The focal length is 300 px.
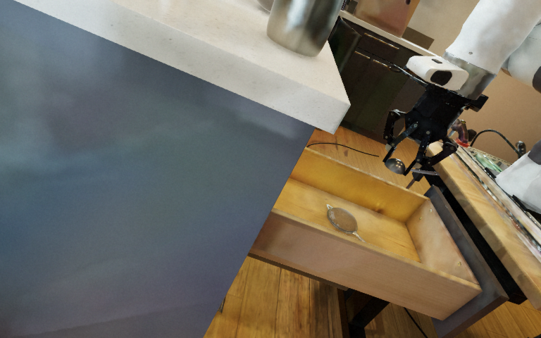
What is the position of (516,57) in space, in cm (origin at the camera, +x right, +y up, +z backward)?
(38.9, 17.6, -46.9)

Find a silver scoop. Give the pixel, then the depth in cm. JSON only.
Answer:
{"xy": [398, 167], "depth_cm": 59.8}

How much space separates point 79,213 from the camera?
44.4cm

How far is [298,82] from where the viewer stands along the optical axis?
288mm

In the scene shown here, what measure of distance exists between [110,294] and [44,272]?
122 millimetres

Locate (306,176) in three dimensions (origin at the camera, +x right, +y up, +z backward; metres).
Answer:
(0.087, -0.018, -0.726)

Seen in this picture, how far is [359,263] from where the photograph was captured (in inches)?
20.02

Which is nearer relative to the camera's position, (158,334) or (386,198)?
(158,334)

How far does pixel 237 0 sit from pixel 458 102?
0.443 m

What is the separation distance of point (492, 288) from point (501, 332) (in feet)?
4.648

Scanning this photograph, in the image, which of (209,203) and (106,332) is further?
(106,332)

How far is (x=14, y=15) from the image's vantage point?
11.81 inches

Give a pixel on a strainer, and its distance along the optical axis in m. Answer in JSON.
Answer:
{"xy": [345, 220], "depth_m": 0.648}

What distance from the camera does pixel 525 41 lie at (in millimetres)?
457

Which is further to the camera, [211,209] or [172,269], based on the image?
[172,269]

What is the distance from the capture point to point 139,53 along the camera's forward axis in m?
0.308

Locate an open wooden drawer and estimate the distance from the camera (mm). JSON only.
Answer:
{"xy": [410, 251], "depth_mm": 684}

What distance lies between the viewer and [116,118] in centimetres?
35.2

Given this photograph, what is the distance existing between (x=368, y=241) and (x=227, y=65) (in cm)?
51.6

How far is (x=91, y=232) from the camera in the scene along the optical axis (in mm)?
464
